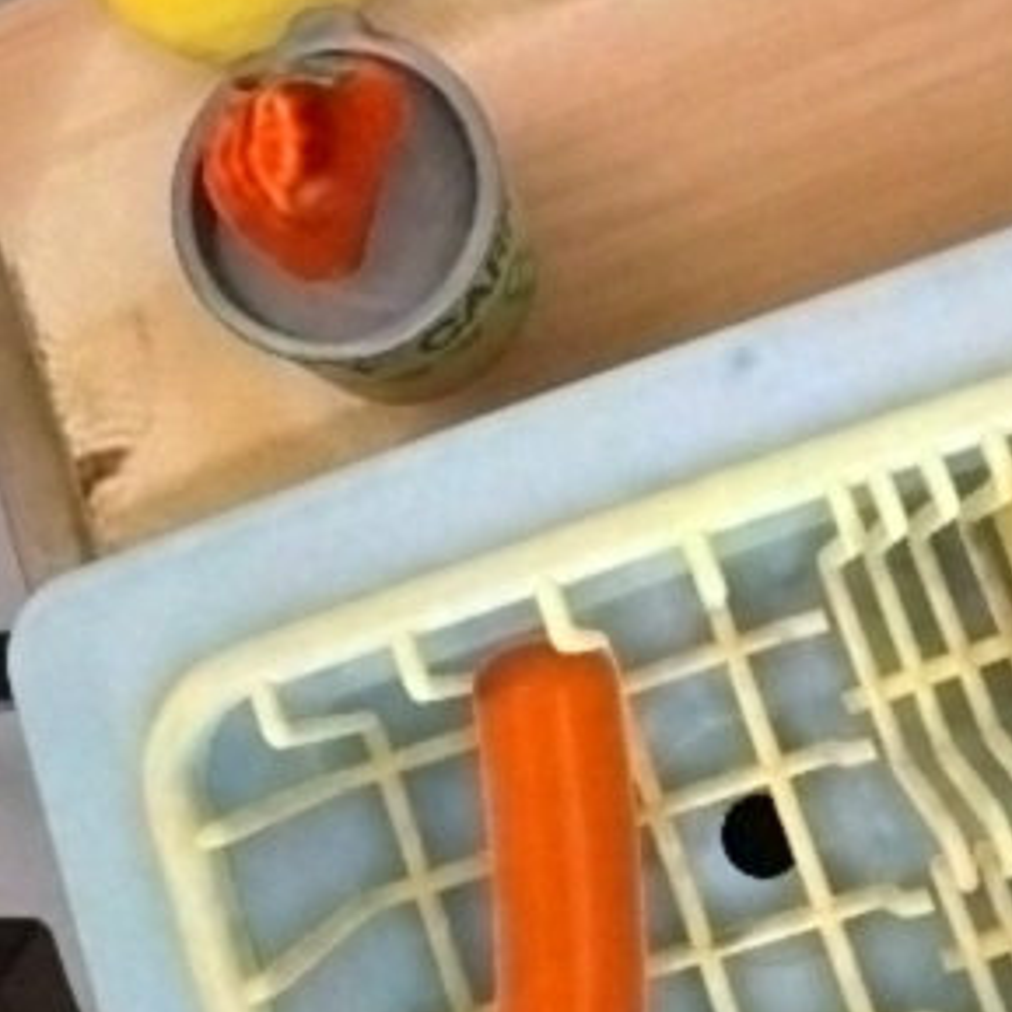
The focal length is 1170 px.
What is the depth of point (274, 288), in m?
0.236
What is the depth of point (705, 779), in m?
0.237
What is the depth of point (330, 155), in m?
0.199
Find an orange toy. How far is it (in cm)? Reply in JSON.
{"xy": [555, 758], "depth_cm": 20.4}
